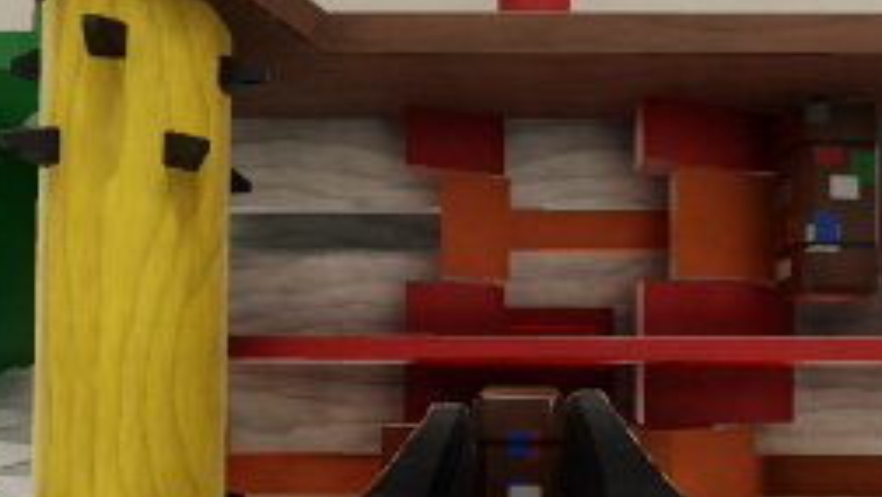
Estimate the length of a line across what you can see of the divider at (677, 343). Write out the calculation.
True size ≈ 2.6 cm
Edges: (677, 280), (677, 422)
Apparent size = 422 - 280 = 142 px
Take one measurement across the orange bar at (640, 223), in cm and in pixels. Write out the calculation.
True size ≈ 6.4 cm
Edges: (441, 223), (776, 223)
Apparent size = 776 - 441 = 335 px
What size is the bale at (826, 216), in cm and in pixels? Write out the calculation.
True size ≈ 3.7 cm
Edges: (826, 94), (826, 301)
Apparent size = 301 - 94 = 207 px
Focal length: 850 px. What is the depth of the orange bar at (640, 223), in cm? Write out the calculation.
Distance from the camera = focal length × true size / apparent size = 850 × 6.4 / 335 = 16.2 cm
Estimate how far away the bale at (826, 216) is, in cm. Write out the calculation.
Distance from the camera = focal length × true size / apparent size = 850 × 3.7 / 207 = 15.2 cm
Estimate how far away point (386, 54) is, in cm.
13.5
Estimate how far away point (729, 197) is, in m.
0.16
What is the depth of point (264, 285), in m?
0.17
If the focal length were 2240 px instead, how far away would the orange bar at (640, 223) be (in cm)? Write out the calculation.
Distance from the camera = focal length × true size / apparent size = 2240 × 6.4 / 335 = 42.8 cm
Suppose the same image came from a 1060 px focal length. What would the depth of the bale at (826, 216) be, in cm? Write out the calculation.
Distance from the camera = focal length × true size / apparent size = 1060 × 3.7 / 207 = 18.9 cm
